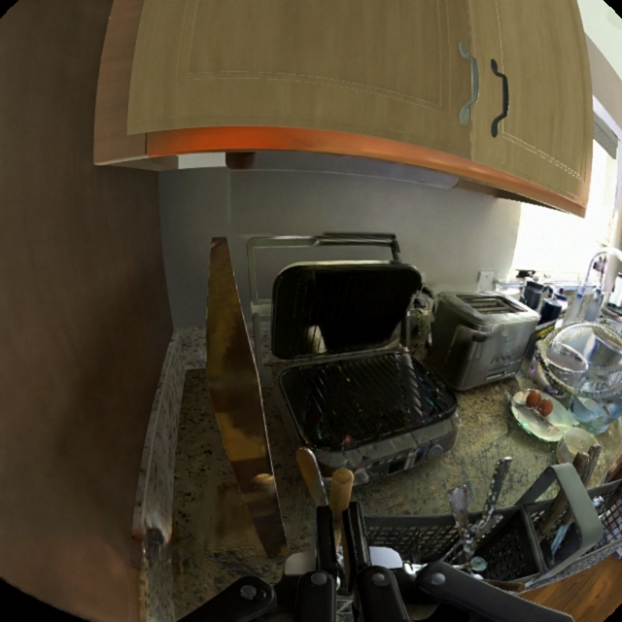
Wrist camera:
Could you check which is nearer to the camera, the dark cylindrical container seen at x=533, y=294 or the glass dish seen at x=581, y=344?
the glass dish
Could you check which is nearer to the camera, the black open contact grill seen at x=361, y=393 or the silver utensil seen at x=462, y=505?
the silver utensil
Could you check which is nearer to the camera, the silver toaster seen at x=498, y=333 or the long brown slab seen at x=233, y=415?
the long brown slab
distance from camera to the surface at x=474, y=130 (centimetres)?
about 30.8 centimetres
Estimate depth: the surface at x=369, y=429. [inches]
about 16.5 inches
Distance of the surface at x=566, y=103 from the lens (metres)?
about 0.314 metres
